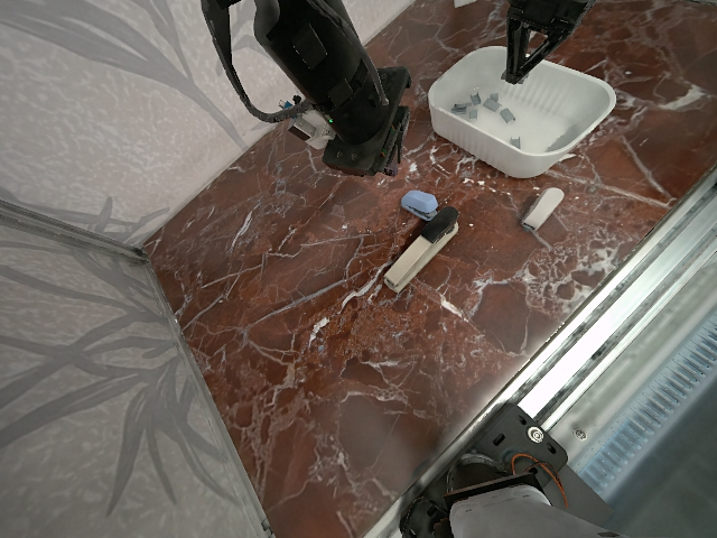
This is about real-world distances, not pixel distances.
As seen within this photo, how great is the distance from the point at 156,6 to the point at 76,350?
1.848ft

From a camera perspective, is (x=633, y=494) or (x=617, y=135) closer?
(x=633, y=494)

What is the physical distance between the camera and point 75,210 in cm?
46.5

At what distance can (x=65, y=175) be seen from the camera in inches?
16.76

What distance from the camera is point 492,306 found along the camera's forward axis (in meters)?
0.33

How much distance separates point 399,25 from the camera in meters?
0.58

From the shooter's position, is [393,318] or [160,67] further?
[160,67]

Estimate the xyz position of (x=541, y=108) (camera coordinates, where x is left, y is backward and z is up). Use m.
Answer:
(-0.322, -0.402, 0.282)

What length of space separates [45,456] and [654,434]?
67.2 cm

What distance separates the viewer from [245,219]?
496mm

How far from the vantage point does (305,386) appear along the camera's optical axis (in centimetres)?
35.7

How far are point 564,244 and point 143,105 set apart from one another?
0.77 metres

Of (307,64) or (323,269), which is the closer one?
(307,64)

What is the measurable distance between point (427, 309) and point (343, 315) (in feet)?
0.44

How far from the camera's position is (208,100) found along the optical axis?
49.5 cm

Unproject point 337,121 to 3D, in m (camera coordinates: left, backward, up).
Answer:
(0.018, -0.200, 0.128)

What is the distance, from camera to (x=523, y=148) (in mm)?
393
